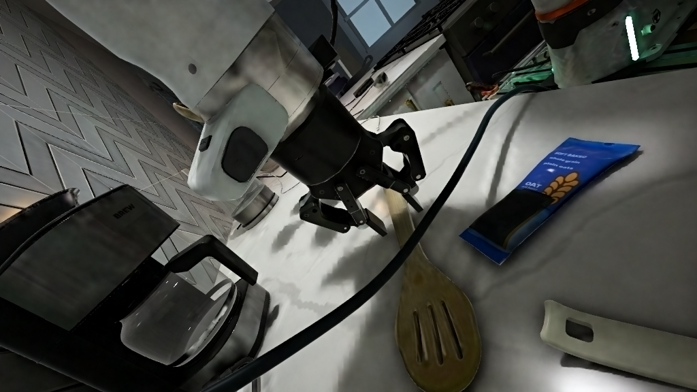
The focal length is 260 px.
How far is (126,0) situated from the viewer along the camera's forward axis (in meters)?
0.122

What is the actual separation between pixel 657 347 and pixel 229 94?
245 mm

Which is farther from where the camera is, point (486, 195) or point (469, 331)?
point (486, 195)

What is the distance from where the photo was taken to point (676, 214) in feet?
0.500

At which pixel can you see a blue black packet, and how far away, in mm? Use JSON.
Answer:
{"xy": [510, 223], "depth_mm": 203}

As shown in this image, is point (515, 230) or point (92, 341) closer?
point (515, 230)

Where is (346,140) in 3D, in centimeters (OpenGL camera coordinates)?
(-0.2, 4.3, -20.5)

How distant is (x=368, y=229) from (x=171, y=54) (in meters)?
0.284

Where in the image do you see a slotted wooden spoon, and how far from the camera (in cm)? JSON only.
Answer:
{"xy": [457, 376], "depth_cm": 16.1}

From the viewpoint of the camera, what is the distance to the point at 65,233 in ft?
0.807

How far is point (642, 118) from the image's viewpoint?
0.687ft

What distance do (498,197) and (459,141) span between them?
5.71 inches

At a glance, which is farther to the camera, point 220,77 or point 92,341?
point 92,341

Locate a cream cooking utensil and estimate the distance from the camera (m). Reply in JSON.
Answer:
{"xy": [606, 346], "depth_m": 0.127}

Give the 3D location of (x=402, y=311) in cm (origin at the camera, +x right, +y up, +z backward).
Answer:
(4.6, -9.7, -22.2)

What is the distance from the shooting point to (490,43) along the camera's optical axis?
3.477 ft

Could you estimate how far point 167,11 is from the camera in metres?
0.129

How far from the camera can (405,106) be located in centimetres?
106.9

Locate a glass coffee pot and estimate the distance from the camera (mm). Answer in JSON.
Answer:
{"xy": [184, 327], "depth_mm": 307}

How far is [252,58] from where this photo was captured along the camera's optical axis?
150 mm

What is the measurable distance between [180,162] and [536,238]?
4.693 ft
